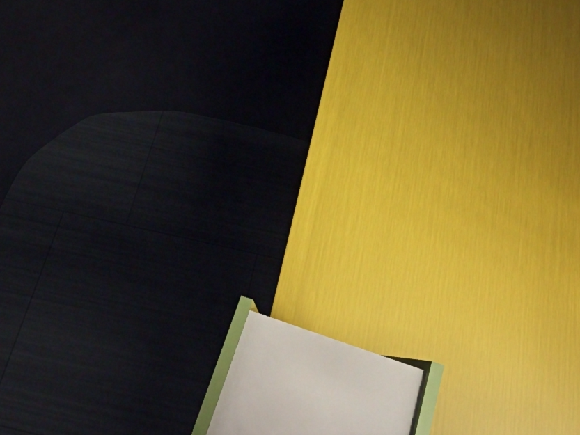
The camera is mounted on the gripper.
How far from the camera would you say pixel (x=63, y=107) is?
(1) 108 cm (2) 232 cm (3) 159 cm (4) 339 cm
1

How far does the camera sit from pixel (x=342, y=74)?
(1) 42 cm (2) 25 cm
1

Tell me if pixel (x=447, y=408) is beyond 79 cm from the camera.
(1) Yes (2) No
2

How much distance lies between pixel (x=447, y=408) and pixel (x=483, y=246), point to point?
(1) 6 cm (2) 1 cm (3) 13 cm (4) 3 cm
3

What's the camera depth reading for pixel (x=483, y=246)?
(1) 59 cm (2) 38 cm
2

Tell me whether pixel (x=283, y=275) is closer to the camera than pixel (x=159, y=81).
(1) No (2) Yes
2

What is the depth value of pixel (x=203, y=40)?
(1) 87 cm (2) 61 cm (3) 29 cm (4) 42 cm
1

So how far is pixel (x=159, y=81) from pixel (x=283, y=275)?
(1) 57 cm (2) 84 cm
2

